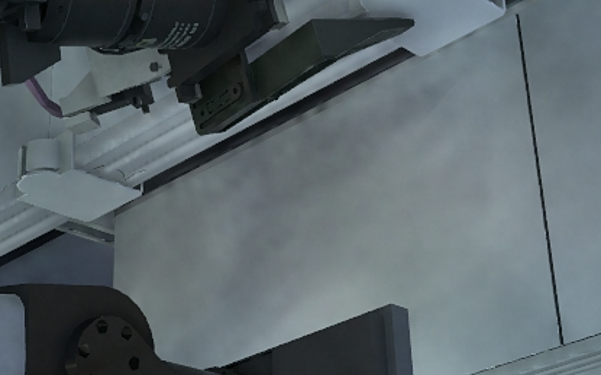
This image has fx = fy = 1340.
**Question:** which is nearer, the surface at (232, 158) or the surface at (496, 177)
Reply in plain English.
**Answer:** The surface at (496, 177) sits closer.

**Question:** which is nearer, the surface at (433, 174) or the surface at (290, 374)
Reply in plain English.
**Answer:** The surface at (290, 374) sits closer.

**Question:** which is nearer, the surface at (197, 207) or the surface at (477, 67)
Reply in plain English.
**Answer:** The surface at (477, 67) sits closer.

